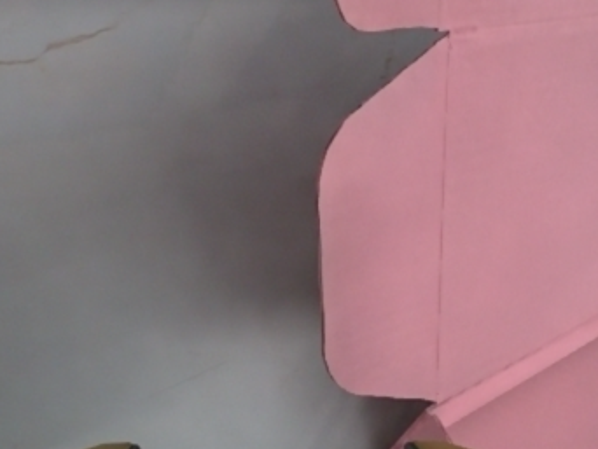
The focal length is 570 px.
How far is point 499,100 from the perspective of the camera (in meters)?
0.149

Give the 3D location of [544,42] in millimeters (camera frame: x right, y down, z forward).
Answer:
(65, -48, 154)

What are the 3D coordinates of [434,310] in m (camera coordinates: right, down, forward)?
(0.036, 0.023, 0.157)

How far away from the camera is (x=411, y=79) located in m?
0.131

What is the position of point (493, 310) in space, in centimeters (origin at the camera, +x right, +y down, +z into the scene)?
(5.7, 2.5, 17.3)

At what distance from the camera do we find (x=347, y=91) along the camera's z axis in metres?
0.244

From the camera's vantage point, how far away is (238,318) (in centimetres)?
19.0

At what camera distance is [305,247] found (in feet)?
0.689

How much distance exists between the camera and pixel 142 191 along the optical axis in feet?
0.616

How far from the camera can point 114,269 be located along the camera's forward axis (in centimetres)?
17.6

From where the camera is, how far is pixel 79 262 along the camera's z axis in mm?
172

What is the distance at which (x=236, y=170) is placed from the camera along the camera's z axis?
0.207m
